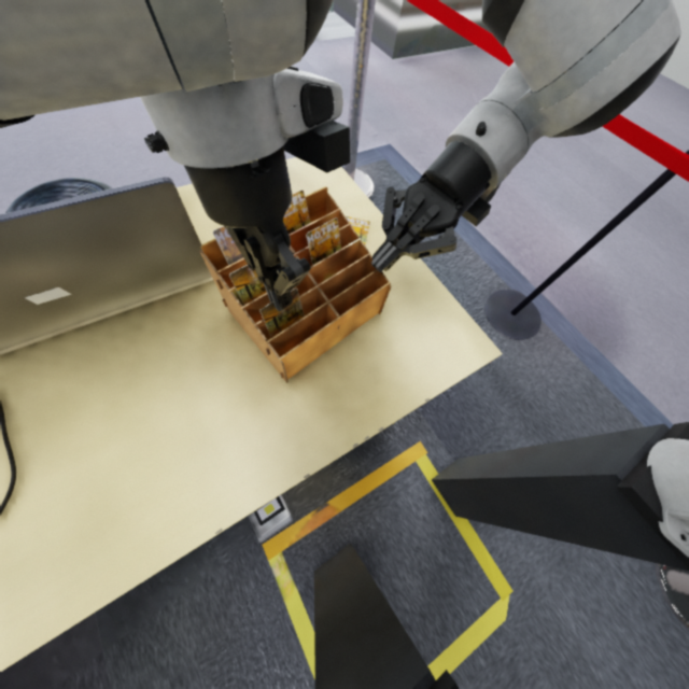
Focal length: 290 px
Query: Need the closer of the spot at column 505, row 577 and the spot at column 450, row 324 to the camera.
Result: the spot at column 450, row 324
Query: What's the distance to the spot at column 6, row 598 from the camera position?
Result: 29.8 centimetres
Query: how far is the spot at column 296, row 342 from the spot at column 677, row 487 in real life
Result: 53.6 centimetres
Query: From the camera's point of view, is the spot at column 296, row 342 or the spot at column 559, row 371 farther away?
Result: the spot at column 559, row 371
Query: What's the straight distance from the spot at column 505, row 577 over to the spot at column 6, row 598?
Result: 122.8 centimetres
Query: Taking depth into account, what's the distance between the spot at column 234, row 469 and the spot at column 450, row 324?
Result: 40.3 centimetres
